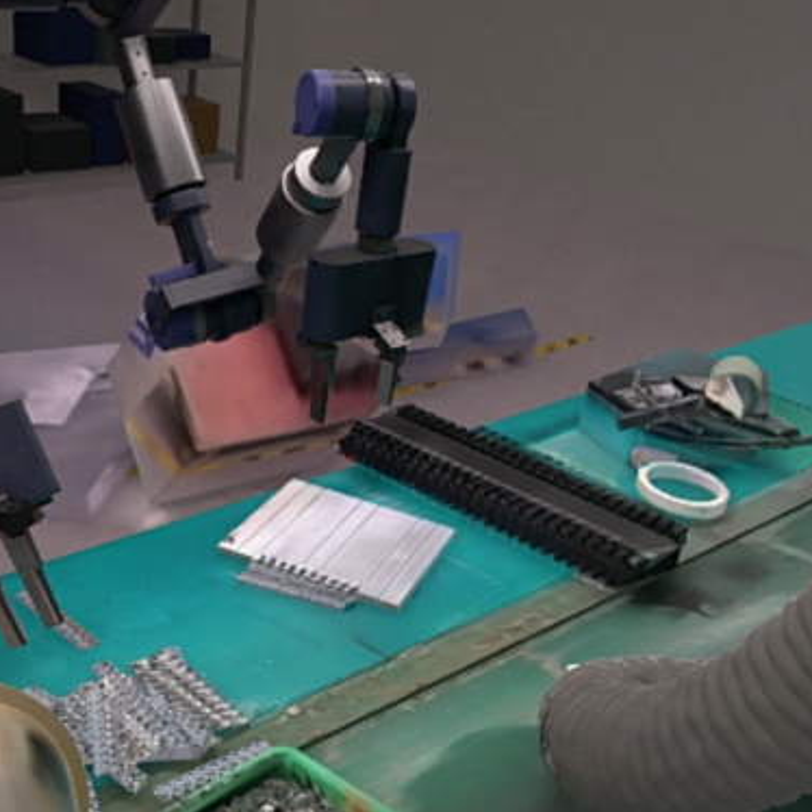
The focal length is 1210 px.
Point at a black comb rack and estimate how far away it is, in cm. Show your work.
Position in the image: (476, 483)
Endpoints: (354, 426), (673, 568)
Apparent size = sqrt((673 - 354)^2 + (568 - 426)^2) = 349 px
Physical size: about 39.1 cm
Depth = focal length * physical size / apparent size = 1210 * 39.1 / 349 = 135.6 cm
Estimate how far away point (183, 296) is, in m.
1.36
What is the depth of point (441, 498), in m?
1.35
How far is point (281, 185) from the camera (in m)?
1.26
